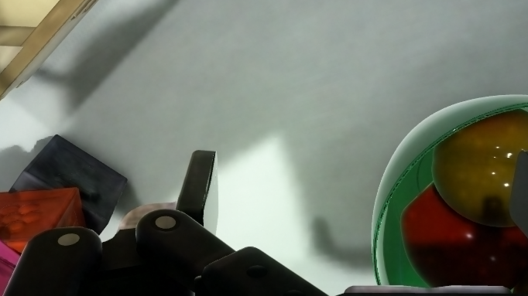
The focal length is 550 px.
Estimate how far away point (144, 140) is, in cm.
35.0
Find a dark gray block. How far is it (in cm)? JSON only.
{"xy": [55, 173], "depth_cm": 31.5}
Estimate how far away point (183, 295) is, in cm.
11.5
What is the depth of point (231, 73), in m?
0.335
